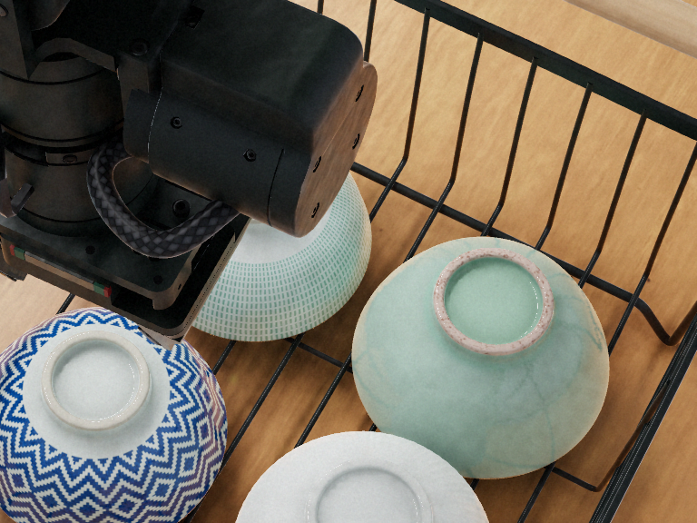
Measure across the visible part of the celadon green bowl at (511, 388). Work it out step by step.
True size ≈ 11.6 cm
Edges: (373, 294), (597, 416)
Size in the image = √((597 - 373)² + (416 - 294)²) = 255 px
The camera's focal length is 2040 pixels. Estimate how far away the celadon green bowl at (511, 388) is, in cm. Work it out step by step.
Depth = focal length · true size / size in the image = 2040 · 11.6 / 255 = 92.8 cm
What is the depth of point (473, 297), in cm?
90.2
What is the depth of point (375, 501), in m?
0.851
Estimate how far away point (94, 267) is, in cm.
69.0
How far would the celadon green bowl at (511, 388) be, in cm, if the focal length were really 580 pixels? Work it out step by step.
Depth = focal length · true size / size in the image = 580 · 11.6 / 255 = 26.4 cm
